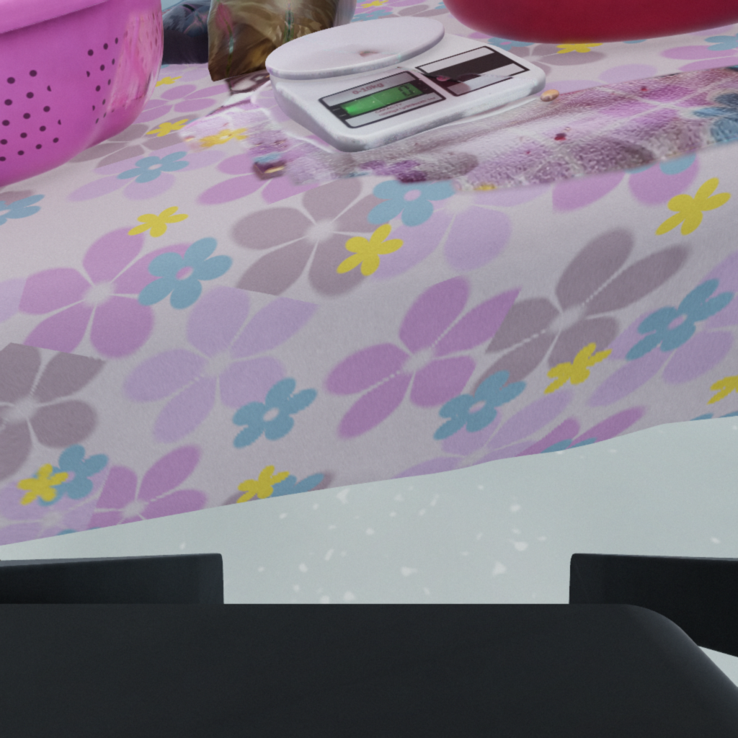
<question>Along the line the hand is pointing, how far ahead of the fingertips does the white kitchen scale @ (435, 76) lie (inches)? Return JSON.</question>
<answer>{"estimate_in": 13}</answer>
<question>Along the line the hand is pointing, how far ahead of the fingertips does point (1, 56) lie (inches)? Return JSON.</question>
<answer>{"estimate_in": 11}</answer>
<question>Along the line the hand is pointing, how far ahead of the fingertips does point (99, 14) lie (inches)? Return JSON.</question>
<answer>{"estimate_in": 12}</answer>
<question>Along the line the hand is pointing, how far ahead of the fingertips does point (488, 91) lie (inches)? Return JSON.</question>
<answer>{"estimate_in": 12}</answer>
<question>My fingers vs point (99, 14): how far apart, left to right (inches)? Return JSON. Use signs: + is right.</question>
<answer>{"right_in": -7}</answer>
